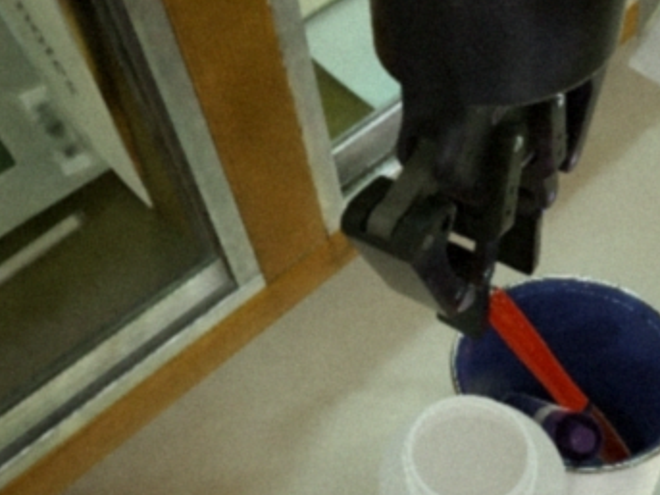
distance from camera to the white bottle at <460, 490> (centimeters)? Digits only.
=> 27.0
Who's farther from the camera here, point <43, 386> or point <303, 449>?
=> point <303, 449>
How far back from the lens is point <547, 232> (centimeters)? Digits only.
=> 47.0
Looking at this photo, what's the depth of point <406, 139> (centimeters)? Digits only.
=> 22.2
